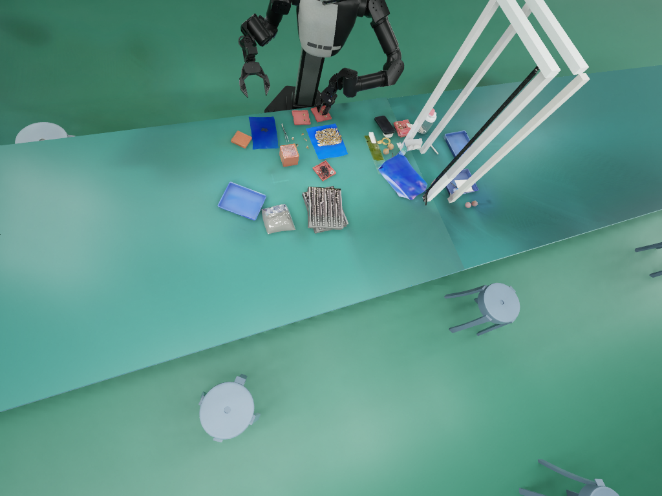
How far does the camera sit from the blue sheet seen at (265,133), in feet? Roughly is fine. I'd say 7 ft.
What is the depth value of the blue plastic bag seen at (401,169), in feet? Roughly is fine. Roughly 7 ft from the viewpoint.
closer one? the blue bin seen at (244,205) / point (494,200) Looks like the blue bin seen at (244,205).
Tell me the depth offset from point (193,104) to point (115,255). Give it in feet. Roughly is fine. Depth difference is -4 ft.
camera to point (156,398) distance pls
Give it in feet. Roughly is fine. The depth is 7 ft.
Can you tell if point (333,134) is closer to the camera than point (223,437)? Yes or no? No
